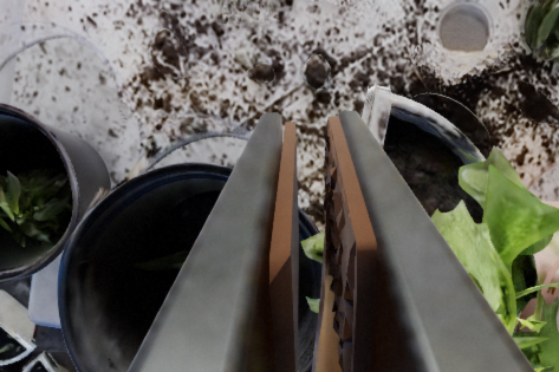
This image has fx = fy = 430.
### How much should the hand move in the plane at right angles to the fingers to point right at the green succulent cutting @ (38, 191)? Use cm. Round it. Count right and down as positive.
(-18, +9)

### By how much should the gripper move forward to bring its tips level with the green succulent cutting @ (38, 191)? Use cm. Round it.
19

